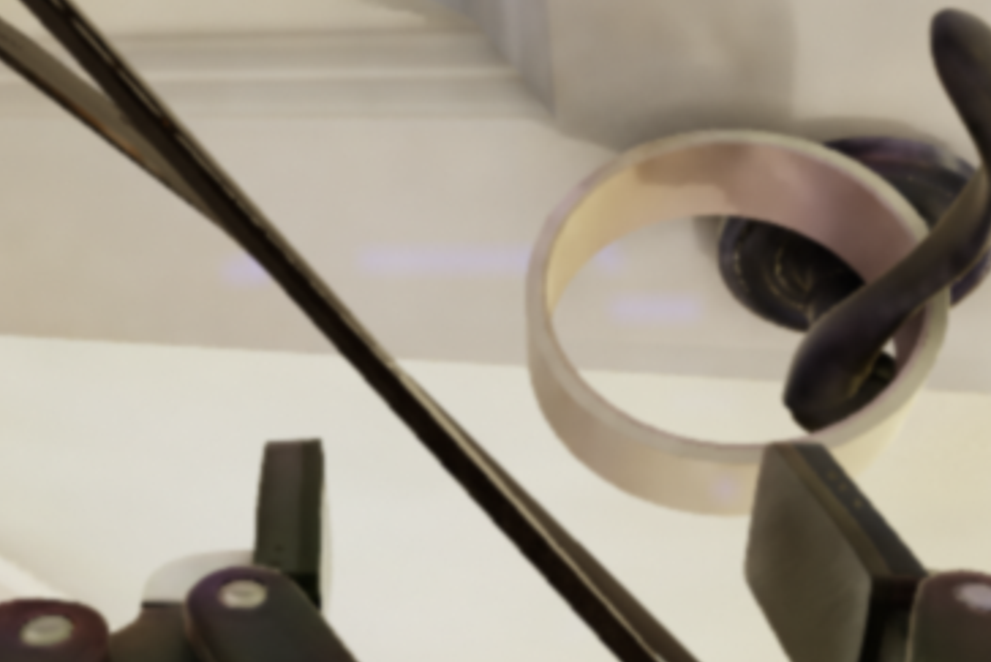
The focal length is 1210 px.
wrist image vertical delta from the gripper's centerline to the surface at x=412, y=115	Up: 0.026 meters
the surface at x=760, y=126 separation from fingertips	0.157 meters
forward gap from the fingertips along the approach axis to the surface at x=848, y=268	0.129 meters
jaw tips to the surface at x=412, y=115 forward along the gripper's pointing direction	0.161 meters
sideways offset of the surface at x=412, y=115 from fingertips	Left: 0.010 meters
